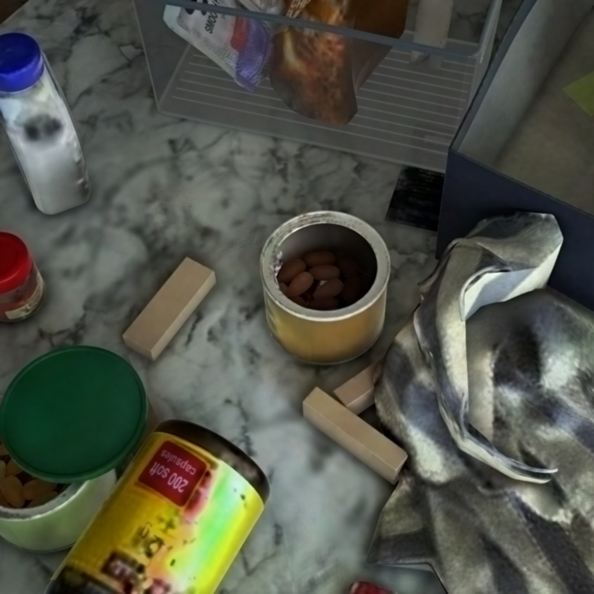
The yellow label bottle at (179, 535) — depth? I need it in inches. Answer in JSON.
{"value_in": 21.9}
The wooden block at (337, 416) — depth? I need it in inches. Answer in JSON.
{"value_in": 25.5}
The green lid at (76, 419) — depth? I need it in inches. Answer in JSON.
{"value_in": 23.8}
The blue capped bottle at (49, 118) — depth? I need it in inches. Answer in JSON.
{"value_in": 27.3}
